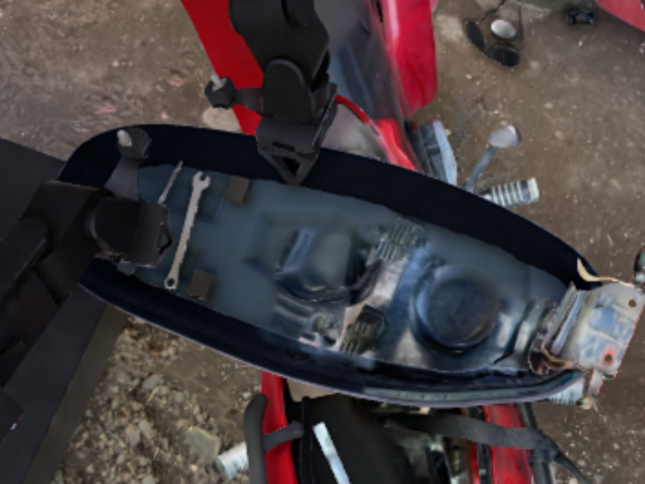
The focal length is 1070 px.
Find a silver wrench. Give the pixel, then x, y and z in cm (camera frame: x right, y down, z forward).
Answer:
[196, 196], at (-15.0, -5.4, 126.9)

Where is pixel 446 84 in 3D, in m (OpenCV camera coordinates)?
(0.253, -0.320, 2.169)

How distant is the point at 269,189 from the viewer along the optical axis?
1.251 meters

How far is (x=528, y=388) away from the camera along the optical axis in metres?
1.067

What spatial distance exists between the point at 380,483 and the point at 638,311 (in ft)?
1.108

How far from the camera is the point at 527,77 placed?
2203 mm

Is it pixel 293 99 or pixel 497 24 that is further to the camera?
pixel 497 24

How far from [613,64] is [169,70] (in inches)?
36.60

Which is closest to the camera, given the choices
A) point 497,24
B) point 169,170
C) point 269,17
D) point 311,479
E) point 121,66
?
point 269,17

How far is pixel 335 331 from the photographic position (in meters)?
1.177

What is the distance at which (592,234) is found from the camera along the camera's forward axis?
206.5cm

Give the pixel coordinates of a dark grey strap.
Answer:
(536, 453)

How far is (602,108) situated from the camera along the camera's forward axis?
2.192 meters

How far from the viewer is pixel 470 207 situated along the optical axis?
1.151 metres

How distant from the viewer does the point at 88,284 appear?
4.063 ft

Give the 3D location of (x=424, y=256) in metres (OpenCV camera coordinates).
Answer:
(0.113, 0.016, 1.183)

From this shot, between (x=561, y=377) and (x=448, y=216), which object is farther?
(x=448, y=216)

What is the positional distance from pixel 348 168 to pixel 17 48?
110.4 centimetres

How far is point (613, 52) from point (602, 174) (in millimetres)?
315

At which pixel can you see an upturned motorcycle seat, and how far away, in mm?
(485, 282), 1165 mm
